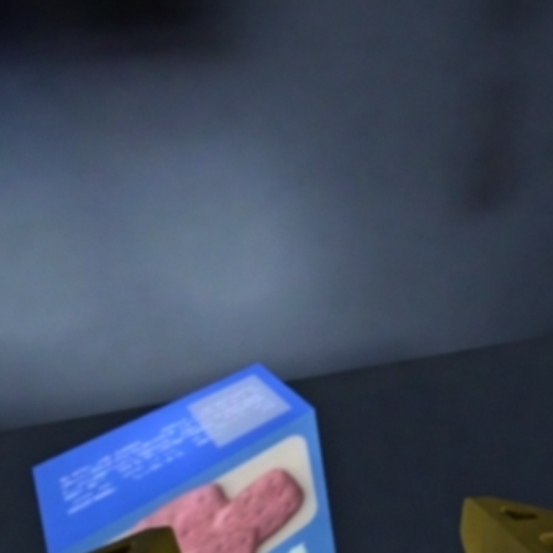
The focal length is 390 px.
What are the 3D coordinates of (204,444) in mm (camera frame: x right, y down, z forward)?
(-23, 57, 121)

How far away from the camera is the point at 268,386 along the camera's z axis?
0.145 meters

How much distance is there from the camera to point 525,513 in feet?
0.213

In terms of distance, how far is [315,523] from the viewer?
0.145 meters

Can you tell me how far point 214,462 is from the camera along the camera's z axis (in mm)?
113

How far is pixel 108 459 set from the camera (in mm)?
123

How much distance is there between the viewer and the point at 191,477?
10.9cm

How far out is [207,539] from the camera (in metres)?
0.116

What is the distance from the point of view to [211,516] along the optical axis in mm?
115

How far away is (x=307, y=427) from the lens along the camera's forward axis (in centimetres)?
12.9

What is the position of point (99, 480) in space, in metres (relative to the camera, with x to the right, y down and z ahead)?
(-0.053, 0.064, 0.114)
